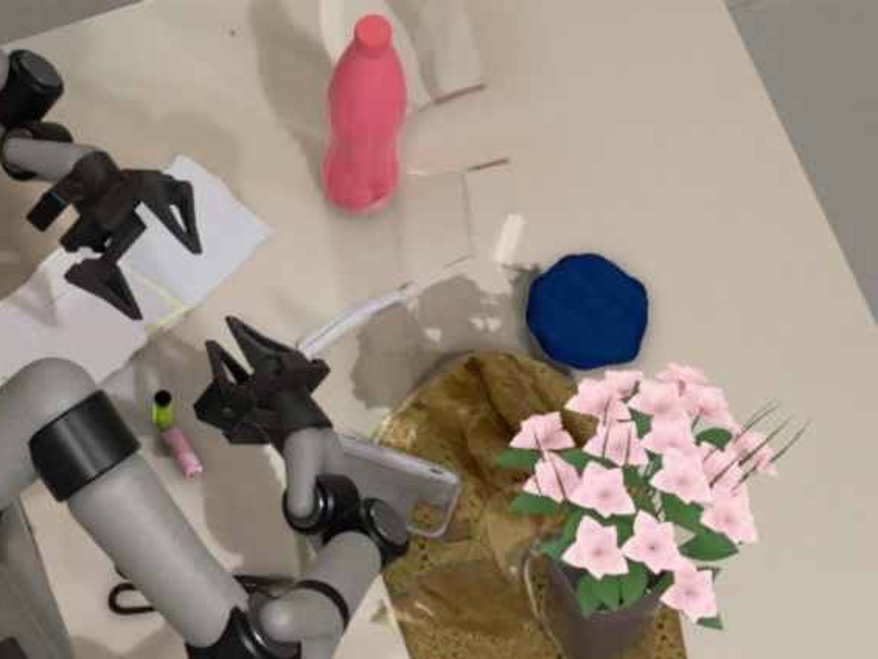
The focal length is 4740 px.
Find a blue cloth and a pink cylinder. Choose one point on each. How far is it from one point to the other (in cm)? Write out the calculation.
Blue cloth: at (577, 334), depth ≈ 463.3 cm
Pink cylinder: at (188, 465), depth ≈ 456.5 cm
Offset in the image plane ≈ 39.9 cm
Depth offset = 463.3 − 456.5 = 6.8 cm
Distance = √(offset in the image plane² + depth offset²) = √(39.9² + 6.8²) = 40.5 cm
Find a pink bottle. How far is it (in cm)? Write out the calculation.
Position in the image: (359, 140)
Edges: (329, 124), (399, 131)
Apparent size = √((399 − 329)² + (131 − 124)²) = 70 px
Physical size ≈ 6.8 cm
Depth = focal length × physical size / apparent size = 4740 × 6.8 / 70 = 460.5 cm
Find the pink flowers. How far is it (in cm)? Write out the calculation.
Position in the image: (622, 518)
Edges: (512, 441), (756, 540)
Apparent size = √((756 − 512)² + (540 − 441)²) = 263 px
Physical size ≈ 24.0 cm
Depth = focal length × physical size / apparent size = 4740 × 24.0 / 263 = 432.5 cm
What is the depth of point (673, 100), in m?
4.795
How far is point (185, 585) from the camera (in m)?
4.024
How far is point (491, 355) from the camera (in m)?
4.622
